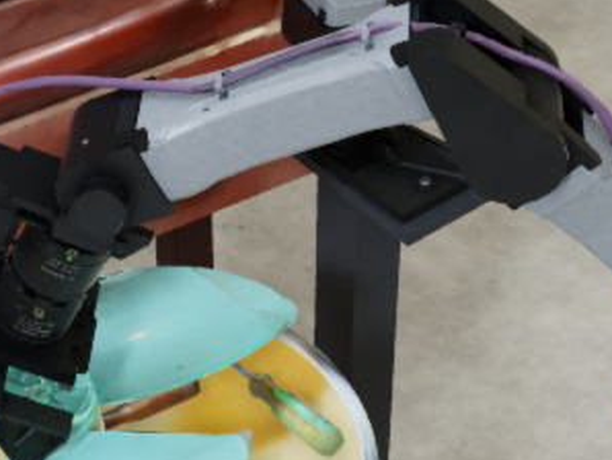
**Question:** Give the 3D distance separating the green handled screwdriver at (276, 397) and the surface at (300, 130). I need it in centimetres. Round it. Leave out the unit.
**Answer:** 33

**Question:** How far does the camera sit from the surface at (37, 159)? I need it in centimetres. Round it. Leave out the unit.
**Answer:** 128

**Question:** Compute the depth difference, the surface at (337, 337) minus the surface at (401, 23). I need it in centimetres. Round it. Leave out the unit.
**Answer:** 62

